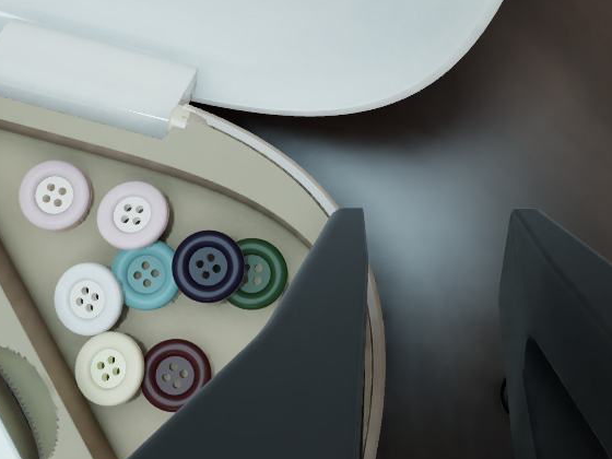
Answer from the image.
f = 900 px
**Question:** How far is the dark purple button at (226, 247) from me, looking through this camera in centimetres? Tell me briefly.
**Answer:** Roughly 13.8 cm from the viewpoint.

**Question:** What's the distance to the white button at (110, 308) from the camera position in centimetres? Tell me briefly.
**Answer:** That's 13.8 cm.

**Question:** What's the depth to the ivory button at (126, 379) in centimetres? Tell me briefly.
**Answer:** 13.7 cm, roughly.

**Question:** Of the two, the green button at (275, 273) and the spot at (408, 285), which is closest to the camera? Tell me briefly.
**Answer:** The green button at (275, 273) is in front.

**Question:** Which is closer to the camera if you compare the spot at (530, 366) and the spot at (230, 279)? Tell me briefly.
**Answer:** The spot at (530, 366), I think.

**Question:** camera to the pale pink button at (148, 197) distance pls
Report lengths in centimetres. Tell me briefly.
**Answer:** 14.0 cm, roughly.

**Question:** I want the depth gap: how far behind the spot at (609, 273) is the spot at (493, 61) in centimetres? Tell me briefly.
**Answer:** About 10.0 cm.

